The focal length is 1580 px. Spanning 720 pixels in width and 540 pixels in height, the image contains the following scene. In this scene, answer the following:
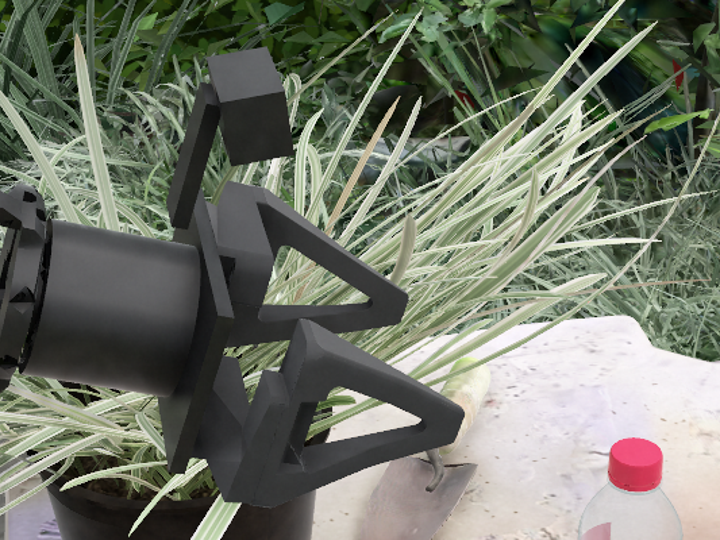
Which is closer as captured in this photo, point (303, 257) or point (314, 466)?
point (314, 466)

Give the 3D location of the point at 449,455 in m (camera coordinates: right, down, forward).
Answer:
(0.071, 0.149, 1.267)

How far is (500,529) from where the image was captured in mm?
1181

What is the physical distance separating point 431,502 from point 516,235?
52.5 cm

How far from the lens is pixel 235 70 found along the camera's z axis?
0.549m

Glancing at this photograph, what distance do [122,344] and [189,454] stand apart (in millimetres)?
45

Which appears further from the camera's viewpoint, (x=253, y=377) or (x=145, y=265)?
(x=253, y=377)

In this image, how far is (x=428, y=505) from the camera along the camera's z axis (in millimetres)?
1203

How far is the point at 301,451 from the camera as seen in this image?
22.24 inches

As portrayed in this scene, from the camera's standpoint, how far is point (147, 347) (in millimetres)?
557

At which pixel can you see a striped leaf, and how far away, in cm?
[42, 159], 112.9 cm

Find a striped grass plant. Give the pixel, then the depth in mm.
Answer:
(451, 227), 954 mm

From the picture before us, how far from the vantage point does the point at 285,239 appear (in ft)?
2.079

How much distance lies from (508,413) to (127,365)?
0.791 meters

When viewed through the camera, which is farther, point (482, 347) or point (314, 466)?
point (482, 347)

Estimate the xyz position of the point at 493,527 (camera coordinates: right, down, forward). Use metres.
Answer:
(0.100, 0.193, 1.184)

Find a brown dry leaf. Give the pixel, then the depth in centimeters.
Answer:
[364,158], 107.4 centimeters

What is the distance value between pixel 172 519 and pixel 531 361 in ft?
1.683

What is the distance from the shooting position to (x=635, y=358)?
54.81 inches

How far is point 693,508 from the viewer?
1199mm
